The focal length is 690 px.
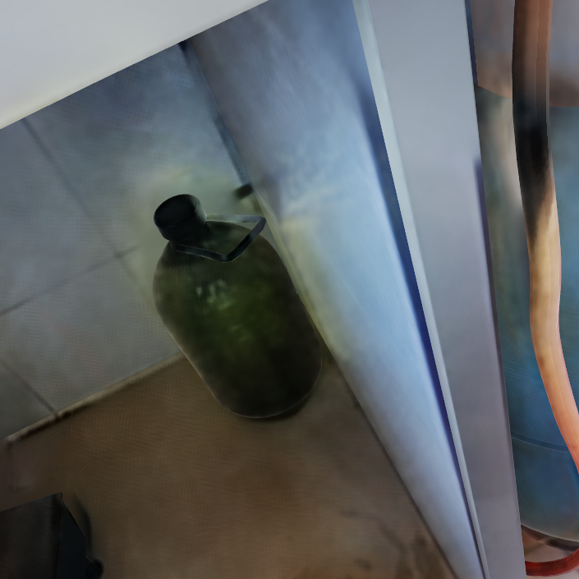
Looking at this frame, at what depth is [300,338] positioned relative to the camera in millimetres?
819

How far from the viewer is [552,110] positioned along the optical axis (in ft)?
1.241

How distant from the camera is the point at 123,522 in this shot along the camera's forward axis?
2.704 feet

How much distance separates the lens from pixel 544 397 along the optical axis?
1.545 feet

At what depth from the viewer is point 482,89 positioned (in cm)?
40.9

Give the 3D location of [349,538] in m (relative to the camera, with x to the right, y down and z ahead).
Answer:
(0.064, 0.268, 0.726)

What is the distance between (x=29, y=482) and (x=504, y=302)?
2.376ft

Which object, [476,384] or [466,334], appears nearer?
[466,334]

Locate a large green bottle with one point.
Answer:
(247, 334)

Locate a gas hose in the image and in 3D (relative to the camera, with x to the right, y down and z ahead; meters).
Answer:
(547, 228), at (0.113, -0.027, 0.300)

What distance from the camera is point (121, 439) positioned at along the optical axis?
91.2cm

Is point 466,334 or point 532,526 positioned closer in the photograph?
point 466,334

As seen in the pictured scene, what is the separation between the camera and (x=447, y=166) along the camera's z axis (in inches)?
7.78

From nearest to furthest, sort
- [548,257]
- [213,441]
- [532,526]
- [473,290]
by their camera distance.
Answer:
1. [473,290]
2. [548,257]
3. [532,526]
4. [213,441]

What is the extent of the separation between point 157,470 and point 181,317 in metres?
0.235

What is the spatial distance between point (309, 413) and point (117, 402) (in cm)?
28.3

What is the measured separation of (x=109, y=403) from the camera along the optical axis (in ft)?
3.158

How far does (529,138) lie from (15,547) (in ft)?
2.291

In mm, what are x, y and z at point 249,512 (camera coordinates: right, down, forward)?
(-46, 256, 783)
